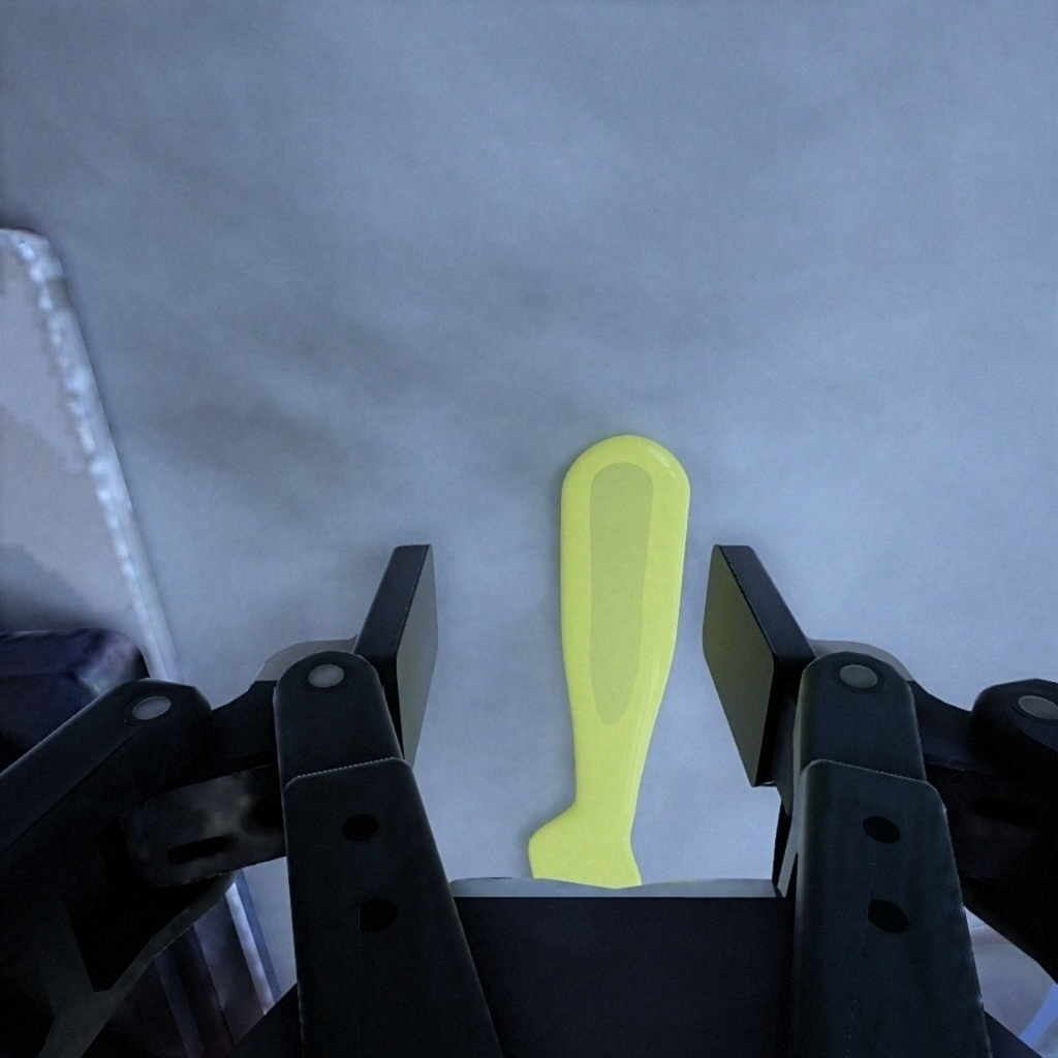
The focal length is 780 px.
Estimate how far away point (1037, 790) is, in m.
0.085
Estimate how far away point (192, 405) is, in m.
0.137
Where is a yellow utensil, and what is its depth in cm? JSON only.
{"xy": [607, 498], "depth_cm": 13.7}
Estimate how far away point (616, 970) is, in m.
0.061
